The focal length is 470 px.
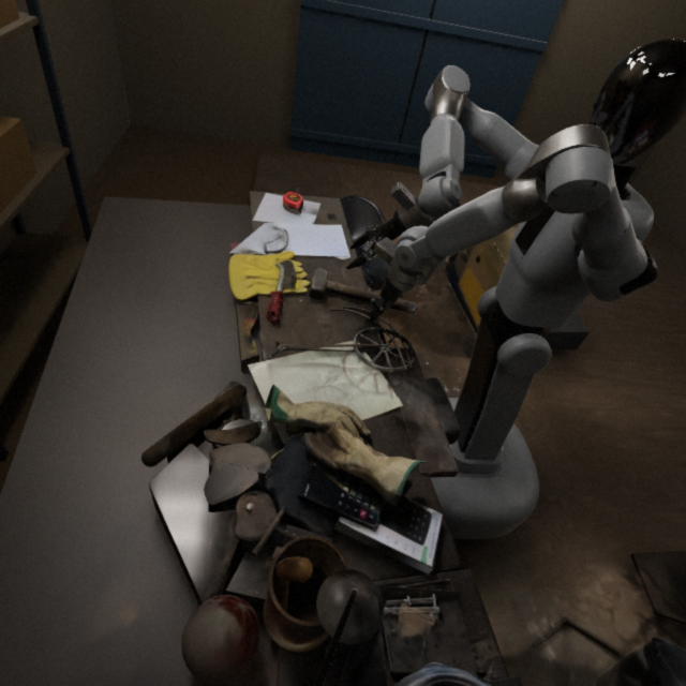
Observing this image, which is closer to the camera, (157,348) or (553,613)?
(157,348)

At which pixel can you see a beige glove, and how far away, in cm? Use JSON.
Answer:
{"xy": [358, 458], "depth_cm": 82.9}

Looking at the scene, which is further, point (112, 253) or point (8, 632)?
point (112, 253)

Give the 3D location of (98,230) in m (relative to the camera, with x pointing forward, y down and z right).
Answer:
(1.440, -0.346, -0.756)

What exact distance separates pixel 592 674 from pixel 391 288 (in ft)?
4.966

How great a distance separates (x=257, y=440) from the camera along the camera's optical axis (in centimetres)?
95.6

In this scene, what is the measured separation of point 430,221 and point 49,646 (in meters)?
1.115

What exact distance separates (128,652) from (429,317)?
2.345 metres

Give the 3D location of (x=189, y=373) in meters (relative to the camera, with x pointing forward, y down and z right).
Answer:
(1.106, 0.072, -0.365)

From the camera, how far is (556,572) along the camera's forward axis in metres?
1.804

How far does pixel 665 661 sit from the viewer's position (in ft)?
4.124

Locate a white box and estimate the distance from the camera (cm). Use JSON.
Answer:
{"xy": [416, 545], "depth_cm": 82.0}

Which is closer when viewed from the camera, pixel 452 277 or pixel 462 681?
pixel 462 681

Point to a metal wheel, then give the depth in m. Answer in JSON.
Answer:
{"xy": [383, 346], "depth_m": 1.185}

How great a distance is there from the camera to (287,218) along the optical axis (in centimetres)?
159.4

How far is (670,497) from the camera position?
2.149 metres

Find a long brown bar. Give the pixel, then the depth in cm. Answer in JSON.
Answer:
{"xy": [148, 458], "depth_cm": 82.4}

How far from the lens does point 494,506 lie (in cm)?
167.7

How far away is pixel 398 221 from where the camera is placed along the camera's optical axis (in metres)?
1.168

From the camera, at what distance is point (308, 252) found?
4.803ft

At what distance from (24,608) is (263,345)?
660 mm
